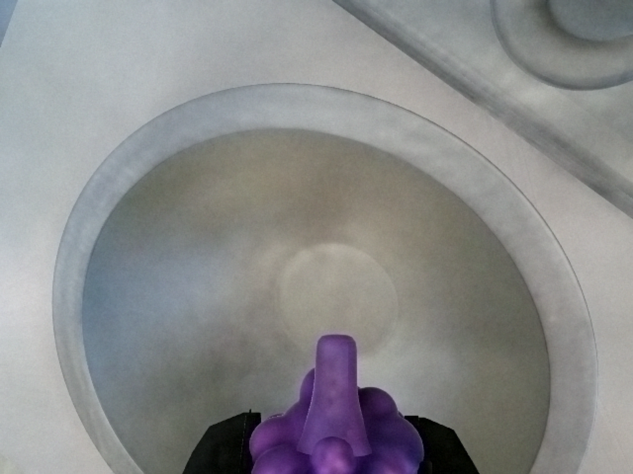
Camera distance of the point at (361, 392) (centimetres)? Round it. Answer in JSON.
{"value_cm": 12}

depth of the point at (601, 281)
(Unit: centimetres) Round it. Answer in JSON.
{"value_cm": 13}

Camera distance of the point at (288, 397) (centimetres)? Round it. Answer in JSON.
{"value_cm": 22}

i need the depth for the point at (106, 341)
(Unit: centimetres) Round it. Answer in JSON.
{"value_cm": 19}

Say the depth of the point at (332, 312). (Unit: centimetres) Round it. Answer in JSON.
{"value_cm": 22}

